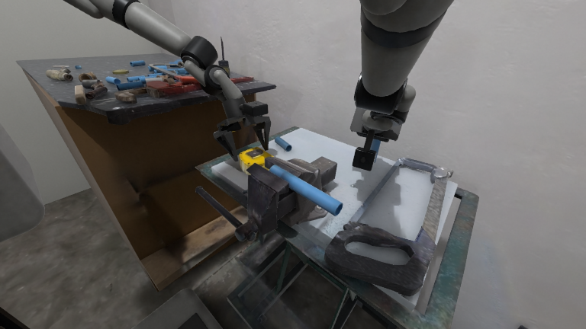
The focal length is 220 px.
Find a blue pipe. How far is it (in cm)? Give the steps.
Location: (303, 186)
Edges: (270, 168), (340, 210)
Span in pixels = sqrt((340 - 270)**2 + (210 - 168)**2) = 82 px
Real span ~ 13.2 cm
Depth = focal length * real span / span in pixels = 220 * 13.2 / 82 = 35.4 cm
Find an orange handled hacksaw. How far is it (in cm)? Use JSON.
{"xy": [191, 79], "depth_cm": 65.5}
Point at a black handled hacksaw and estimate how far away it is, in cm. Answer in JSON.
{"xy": [398, 277], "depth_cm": 31.4}
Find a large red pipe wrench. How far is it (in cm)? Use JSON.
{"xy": [169, 88], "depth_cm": 61.9}
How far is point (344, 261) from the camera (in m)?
0.335
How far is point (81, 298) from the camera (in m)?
1.004
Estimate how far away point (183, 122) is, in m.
0.807
